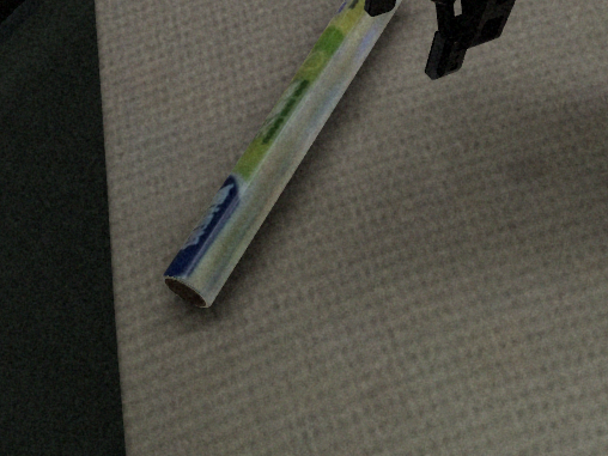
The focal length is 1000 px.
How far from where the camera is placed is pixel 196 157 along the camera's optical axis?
0.746m

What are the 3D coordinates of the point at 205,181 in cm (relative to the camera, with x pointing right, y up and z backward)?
(-7.3, 3.5, -73.4)

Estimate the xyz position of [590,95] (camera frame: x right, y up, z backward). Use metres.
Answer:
(0.209, 0.097, -0.728)

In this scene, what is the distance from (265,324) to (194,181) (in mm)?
131

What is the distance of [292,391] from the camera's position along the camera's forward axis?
0.645 m

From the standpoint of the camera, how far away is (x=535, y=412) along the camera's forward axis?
2.031 feet

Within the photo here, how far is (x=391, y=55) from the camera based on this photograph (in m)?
0.770

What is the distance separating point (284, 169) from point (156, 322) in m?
0.138

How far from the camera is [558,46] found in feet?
2.472

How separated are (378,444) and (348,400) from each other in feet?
0.113

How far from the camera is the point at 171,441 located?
63.9 centimetres

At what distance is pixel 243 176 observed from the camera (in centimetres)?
68.4

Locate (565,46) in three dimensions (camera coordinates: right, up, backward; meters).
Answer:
(0.197, 0.137, -0.753)

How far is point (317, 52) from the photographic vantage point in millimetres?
731

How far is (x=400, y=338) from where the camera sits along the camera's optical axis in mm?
654

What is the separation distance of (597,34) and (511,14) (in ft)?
0.219
